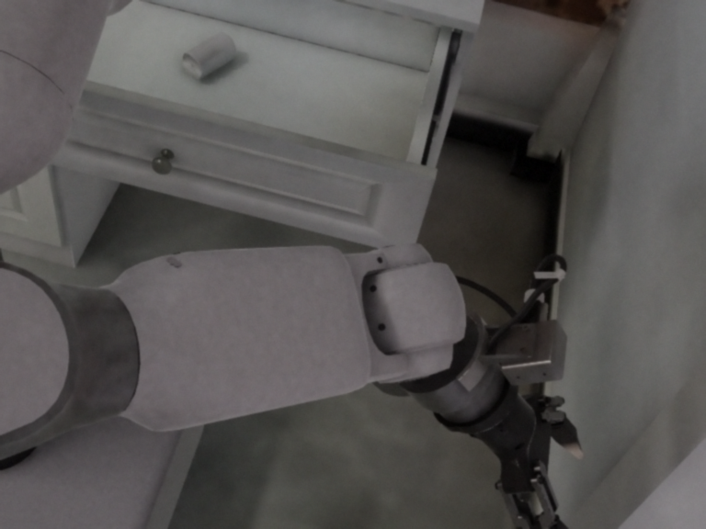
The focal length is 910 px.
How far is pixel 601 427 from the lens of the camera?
125.9 cm

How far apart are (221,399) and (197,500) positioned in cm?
105.4

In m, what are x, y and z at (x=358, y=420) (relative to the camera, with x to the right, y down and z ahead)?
(0.011, 0.276, 1.616)

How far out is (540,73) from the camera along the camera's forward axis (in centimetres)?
196.3

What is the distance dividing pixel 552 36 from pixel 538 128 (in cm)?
21.4

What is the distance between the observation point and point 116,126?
1.016m

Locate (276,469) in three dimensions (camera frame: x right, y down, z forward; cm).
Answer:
(-12.9, 34.6, 153.7)

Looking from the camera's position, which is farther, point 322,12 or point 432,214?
point 432,214

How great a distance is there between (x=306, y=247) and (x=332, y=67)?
688 millimetres

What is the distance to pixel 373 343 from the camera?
0.613 m

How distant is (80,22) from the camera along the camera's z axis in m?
0.489

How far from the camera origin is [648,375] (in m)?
1.140

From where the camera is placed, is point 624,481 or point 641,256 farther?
point 641,256

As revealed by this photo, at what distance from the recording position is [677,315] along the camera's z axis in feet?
3.617

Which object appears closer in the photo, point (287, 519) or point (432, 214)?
point (287, 519)

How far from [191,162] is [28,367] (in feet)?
2.171

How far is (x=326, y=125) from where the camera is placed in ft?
3.763
